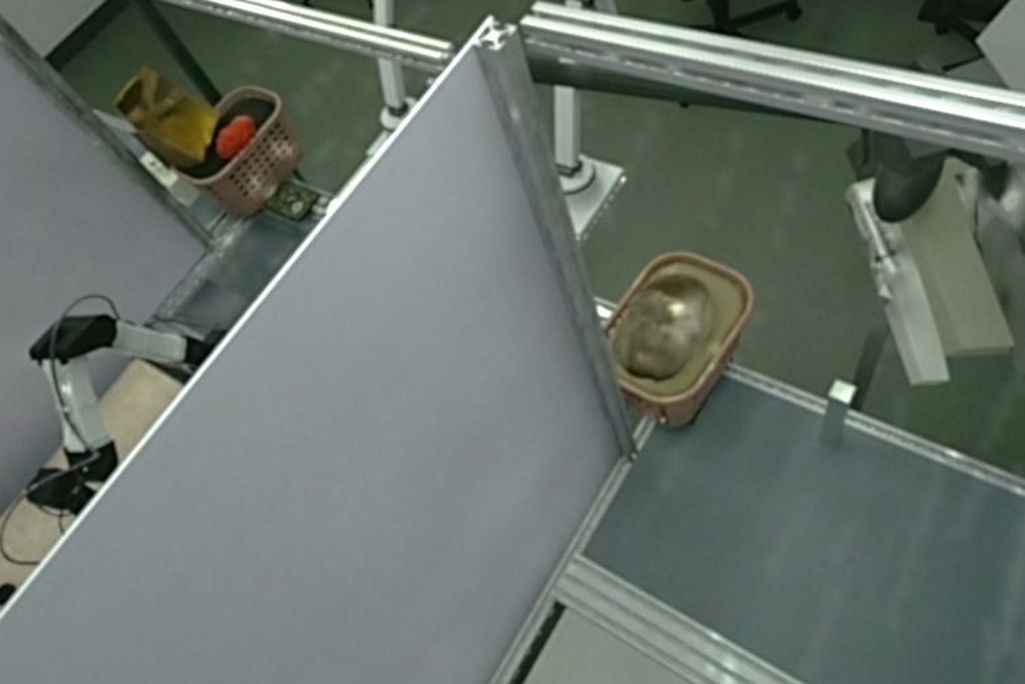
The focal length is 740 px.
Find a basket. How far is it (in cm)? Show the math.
Location: (226, 183)
Endpoints: (208, 199), (281, 103)
Size in pixels = √((281 - 208)² + (199 - 103)²) = 121 px
True size ≈ 31.4 cm
Distance = focal length × true size / size in pixels = 740 × 31.4 / 121 = 192.0 cm
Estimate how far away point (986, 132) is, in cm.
48.5
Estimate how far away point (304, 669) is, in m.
0.798
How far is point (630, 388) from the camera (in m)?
1.301
